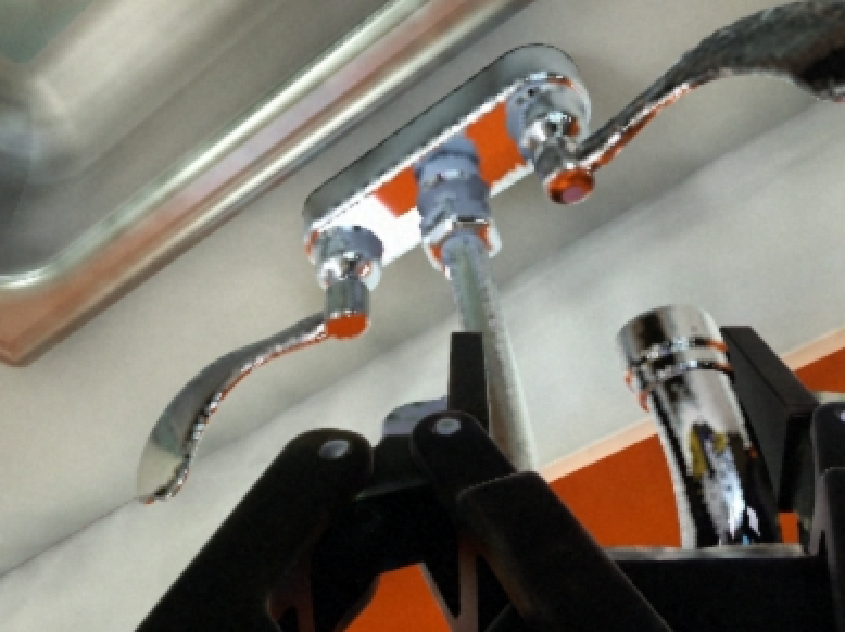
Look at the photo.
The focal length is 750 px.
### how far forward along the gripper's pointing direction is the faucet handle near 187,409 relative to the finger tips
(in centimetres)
approximately 11.4 cm

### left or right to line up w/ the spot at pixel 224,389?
left

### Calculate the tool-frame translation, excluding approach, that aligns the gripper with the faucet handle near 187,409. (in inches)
left 5.5 in, down 3.1 in

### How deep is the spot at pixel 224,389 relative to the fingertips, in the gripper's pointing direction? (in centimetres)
approximately 11.6 cm

